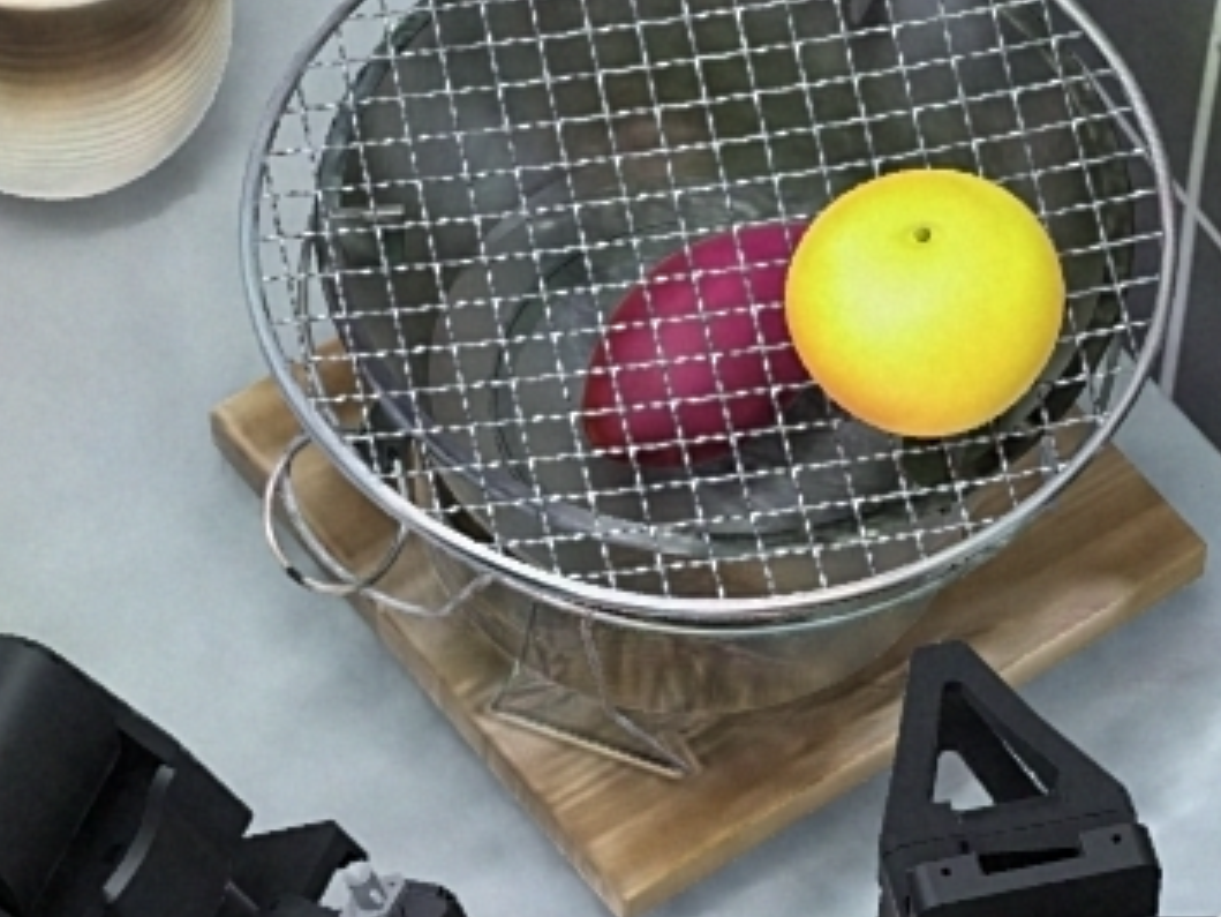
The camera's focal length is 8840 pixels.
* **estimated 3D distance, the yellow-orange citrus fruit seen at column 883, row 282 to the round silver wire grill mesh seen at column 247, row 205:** 0.6 feet
